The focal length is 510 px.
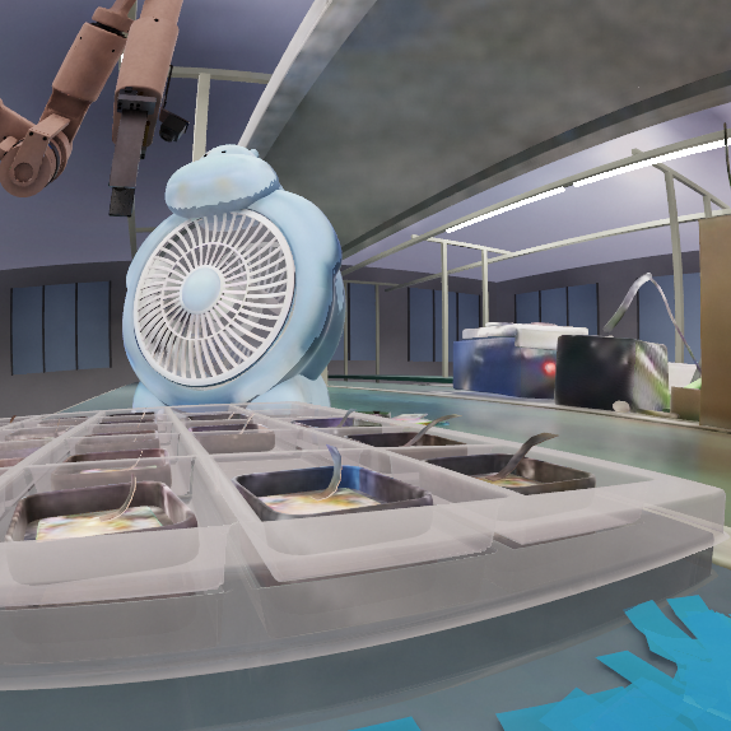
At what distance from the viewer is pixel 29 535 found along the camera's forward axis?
0.092m

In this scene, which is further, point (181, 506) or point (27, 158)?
point (27, 158)

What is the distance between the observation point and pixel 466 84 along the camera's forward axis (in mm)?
609

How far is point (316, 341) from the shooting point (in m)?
0.470

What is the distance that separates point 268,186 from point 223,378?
0.200 m

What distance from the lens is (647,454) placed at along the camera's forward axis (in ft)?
1.066

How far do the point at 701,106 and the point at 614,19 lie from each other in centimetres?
19.5

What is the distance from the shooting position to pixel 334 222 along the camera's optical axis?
128.9 centimetres

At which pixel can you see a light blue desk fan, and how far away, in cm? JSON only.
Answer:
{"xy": [262, 297], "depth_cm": 46.6}

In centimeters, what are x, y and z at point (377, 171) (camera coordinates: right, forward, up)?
(2.7, 94.2, 38.0)

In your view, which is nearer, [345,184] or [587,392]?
[587,392]

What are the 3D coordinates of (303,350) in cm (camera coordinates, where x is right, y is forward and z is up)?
(-5.6, 46.4, 1.4)

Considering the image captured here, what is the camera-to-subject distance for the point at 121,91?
40.9cm

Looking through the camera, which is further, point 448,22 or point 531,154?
point 531,154

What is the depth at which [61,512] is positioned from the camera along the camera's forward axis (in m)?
0.109

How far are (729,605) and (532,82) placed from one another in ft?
2.207

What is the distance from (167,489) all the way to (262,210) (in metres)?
0.422

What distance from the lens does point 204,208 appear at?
0.489 meters
